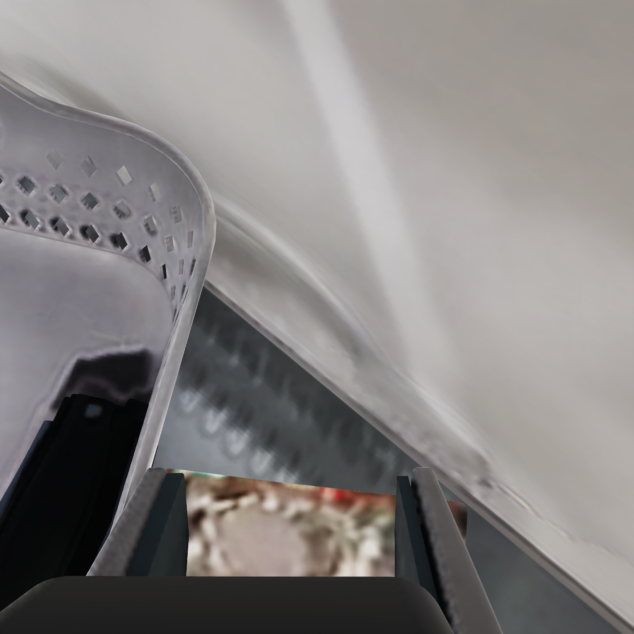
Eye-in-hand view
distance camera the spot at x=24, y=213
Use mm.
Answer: The camera sees the spot at x=24, y=213 at a depth of 257 mm.
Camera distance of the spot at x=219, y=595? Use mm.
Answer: The camera sees the spot at x=219, y=595 at a depth of 33 mm.
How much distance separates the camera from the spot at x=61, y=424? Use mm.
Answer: From the viewpoint of this photo, the spot at x=61, y=424 is 218 mm away.
